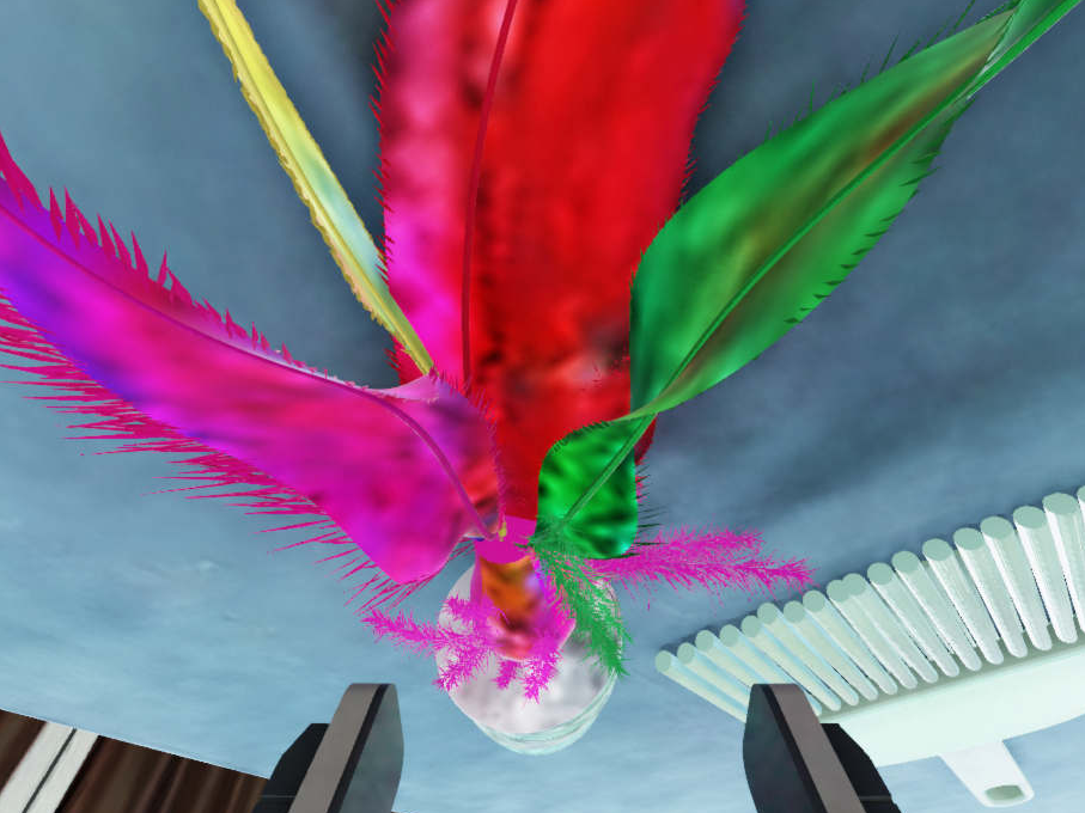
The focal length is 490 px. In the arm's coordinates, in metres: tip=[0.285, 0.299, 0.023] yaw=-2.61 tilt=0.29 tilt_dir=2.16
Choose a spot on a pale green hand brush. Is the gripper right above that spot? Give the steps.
Pale green hand brush: pixel (979, 702)
Going straight down, the gripper lands at: (570, 630)
Error right in the image ~ 0.129 m
Error up in the image ~ -0.072 m
Image right, in the arm's axes = (cos(yaw), sin(yaw)) = (cos(-2.61), sin(-2.61)) = (-0.862, -0.507)
Image up, in the arm's axes = (-sin(yaw), cos(yaw)) = (0.507, -0.862)
Move = error right * image right + error up * image up = 0.129 * (-0.862, -0.507) + (-0.072) * (0.507, -0.862) = (-0.148, -0.003) m
New position = tip + move = (0.285, 0.299) + (-0.148, -0.003) = (0.137, 0.296) m
Length of the move = sqrt((-0.148)**2 + (-0.003)**2) = 0.148 m
Lined up (within 0.02 m)? 0.148 >= 0.02, so no
